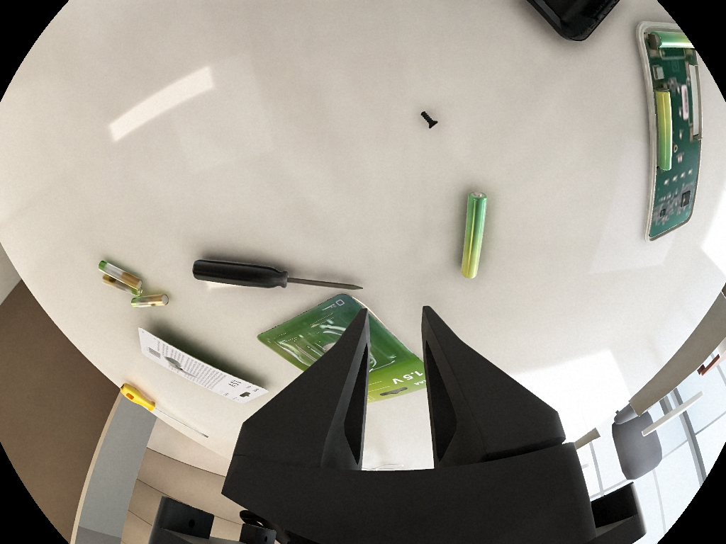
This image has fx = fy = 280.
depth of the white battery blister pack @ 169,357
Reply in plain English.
Close to 191 millimetres.
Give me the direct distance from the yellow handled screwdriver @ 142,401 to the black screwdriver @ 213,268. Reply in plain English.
My estimate is 395 millimetres.
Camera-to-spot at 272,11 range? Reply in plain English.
About 61 millimetres.
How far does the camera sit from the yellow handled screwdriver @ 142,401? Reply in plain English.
About 310 millimetres.
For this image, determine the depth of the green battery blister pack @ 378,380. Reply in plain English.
Around 197 millimetres.
